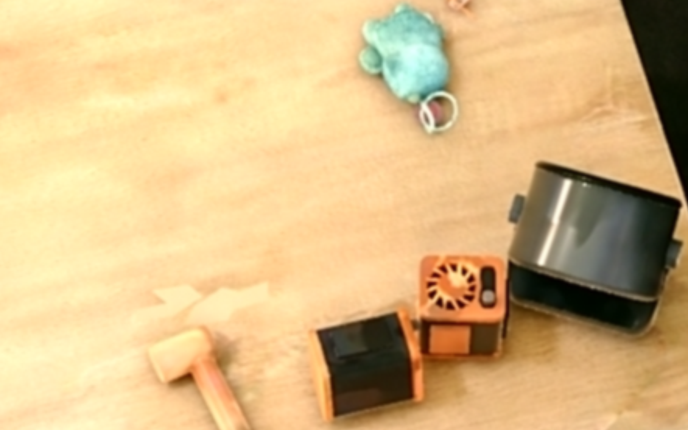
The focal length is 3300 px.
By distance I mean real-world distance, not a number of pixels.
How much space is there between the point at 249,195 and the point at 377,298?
16.7cm

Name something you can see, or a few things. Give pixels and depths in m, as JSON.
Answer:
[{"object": "teal plush keychain", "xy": [403, 69], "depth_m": 3.258}, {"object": "orange black box", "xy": [371, 366], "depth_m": 3.056}, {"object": "dark grey cylinder", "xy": [587, 254], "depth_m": 3.024}]

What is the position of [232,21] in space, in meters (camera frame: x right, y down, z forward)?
(-0.112, -0.194, 3.321)

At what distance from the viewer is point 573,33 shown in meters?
3.32

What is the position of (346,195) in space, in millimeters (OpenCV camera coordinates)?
(2, -19, 3230)

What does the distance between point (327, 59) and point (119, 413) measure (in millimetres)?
430

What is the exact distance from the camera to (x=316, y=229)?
3.21 metres

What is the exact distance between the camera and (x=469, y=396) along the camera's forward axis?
10.275 ft

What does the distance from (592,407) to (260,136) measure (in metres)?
0.43

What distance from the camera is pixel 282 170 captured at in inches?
127.67

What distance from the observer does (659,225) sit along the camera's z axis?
3046 millimetres

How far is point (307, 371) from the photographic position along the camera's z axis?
3144mm

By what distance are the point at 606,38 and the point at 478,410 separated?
430 millimetres

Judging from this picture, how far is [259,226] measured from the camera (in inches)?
126.55

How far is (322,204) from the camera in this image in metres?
3.23
